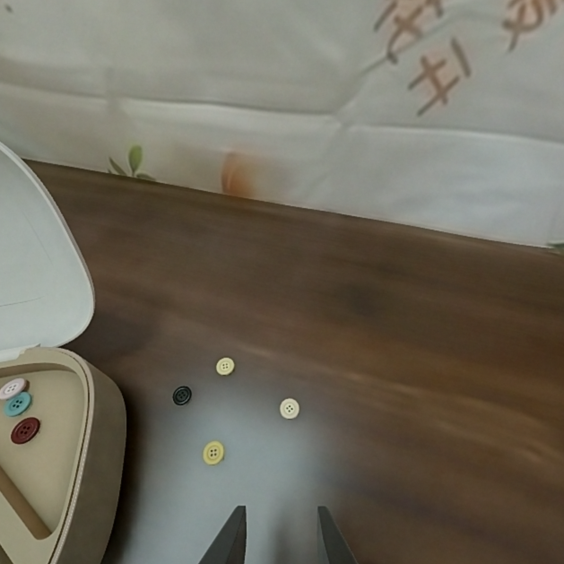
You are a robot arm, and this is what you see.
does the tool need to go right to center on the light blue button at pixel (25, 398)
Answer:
no
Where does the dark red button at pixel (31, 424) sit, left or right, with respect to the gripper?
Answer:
left
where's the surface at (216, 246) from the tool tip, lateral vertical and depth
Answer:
left 63 mm; up 91 mm; forward 168 mm
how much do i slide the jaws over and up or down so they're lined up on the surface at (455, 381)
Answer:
right 105 mm; up 8 mm
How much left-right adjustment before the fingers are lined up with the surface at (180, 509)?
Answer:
left 51 mm
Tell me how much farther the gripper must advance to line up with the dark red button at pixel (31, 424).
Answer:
36 mm
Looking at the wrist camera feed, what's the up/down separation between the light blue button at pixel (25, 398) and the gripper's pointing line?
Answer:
up 19 mm
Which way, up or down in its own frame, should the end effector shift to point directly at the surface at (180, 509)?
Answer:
down
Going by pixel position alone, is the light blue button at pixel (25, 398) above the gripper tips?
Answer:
yes
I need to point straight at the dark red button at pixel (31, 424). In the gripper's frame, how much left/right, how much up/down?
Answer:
left 116 mm; up 11 mm
